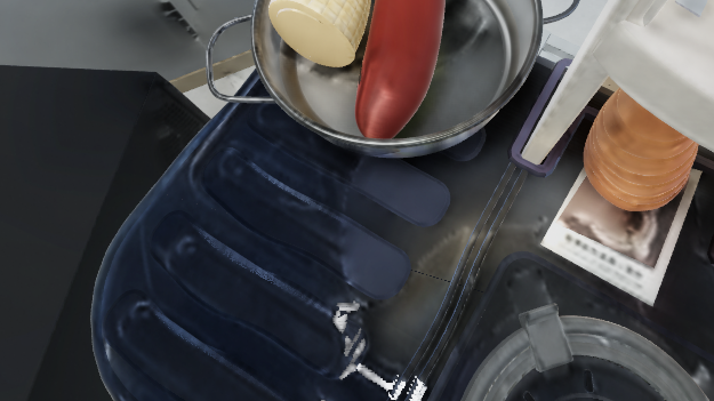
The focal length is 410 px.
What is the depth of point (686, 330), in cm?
13.2
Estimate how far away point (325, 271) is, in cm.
14.3
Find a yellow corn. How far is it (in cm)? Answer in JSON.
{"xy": [319, 8], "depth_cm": 13.7}
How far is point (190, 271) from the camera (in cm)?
14.2
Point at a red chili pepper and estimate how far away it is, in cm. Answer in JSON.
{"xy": [385, 111], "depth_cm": 13.9}
